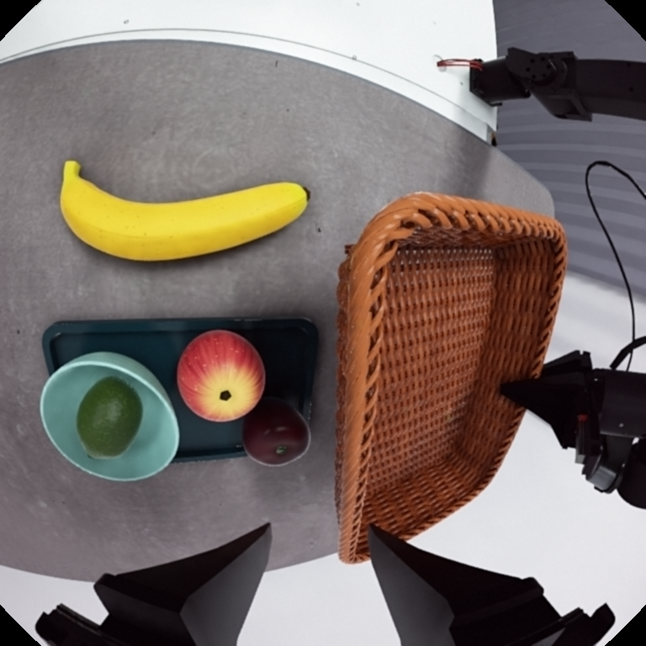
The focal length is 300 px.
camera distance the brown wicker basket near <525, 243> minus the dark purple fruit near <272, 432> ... -0.045 m.
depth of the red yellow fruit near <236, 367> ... 0.194 m.
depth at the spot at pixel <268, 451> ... 0.239 m.
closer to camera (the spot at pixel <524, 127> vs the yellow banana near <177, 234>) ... The yellow banana near <177, 234>.
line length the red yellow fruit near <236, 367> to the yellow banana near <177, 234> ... 0.099 m.
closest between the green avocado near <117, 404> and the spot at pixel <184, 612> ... The spot at pixel <184, 612>.
